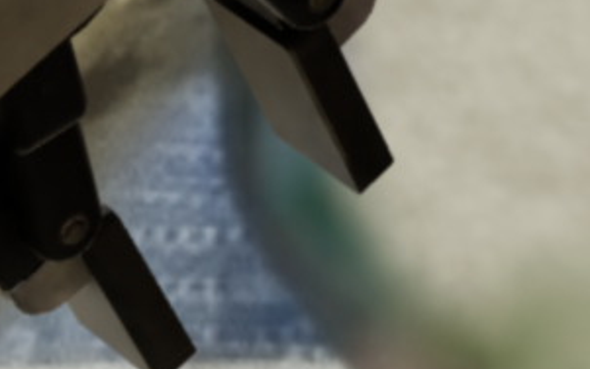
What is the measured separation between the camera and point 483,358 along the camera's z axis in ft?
2.211

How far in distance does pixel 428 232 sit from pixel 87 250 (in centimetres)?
18.7

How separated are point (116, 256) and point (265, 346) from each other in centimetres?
16.7

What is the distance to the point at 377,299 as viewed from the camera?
0.679 metres

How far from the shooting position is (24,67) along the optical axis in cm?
35.6

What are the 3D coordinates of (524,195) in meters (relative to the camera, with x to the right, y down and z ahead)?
(0.046, 0.002, 0.687)

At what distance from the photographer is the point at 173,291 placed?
0.678m

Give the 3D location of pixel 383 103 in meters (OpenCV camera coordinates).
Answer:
(0.018, -0.016, 0.694)

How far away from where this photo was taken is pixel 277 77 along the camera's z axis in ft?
1.738

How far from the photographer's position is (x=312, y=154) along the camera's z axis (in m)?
0.546

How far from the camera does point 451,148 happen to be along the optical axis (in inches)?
27.19

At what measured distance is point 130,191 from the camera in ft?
2.245

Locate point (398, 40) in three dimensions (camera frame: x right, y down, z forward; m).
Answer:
(0.021, -0.029, 0.699)

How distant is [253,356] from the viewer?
67.4cm
